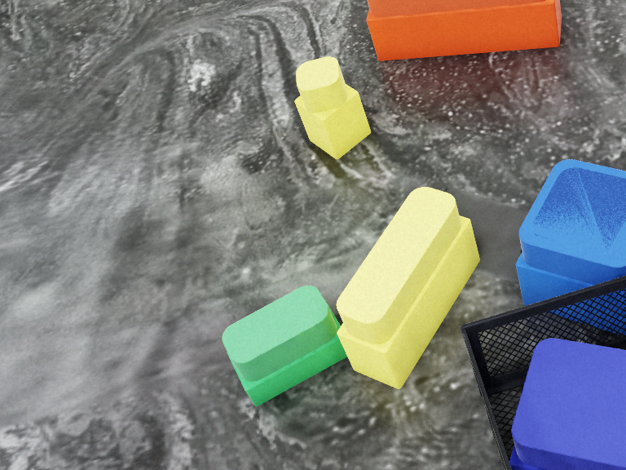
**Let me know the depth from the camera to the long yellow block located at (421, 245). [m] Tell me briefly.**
Approximately 0.529 meters.

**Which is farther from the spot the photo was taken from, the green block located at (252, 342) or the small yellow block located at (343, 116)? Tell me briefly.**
The small yellow block is deeper.

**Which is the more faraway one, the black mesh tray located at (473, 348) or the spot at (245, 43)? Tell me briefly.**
The spot at (245, 43), it's more distant.

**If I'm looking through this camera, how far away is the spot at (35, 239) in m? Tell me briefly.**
It's roughly 0.701 meters from the lens.

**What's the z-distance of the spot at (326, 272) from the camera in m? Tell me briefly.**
Roughly 0.611 meters.

